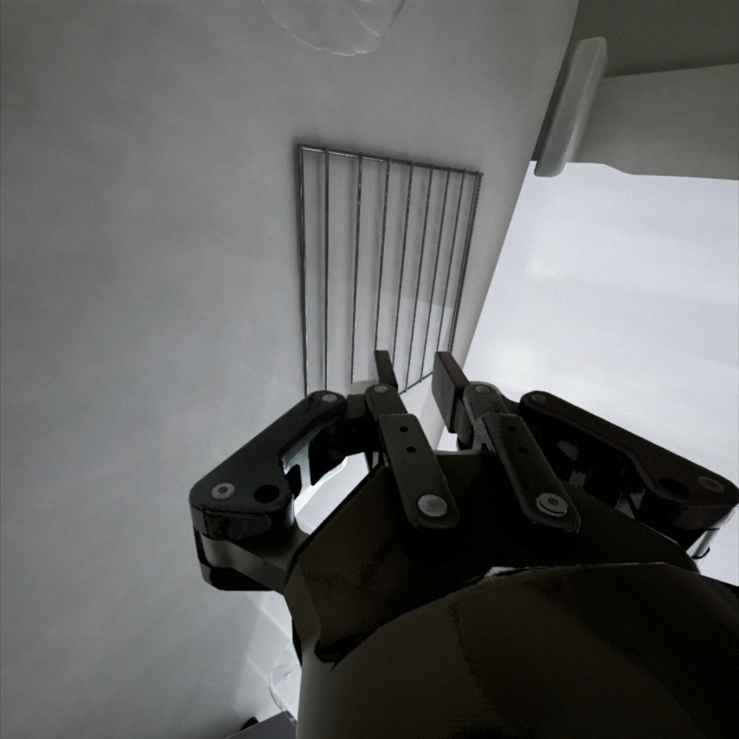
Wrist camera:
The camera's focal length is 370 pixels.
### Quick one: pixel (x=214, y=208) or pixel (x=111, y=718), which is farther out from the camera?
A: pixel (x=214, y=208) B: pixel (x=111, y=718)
B

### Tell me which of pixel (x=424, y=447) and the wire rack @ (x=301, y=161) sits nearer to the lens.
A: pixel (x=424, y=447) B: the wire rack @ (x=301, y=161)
A

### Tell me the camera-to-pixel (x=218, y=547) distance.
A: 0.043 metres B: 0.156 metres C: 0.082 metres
C

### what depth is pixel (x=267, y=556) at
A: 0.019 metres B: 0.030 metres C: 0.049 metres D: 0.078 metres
D

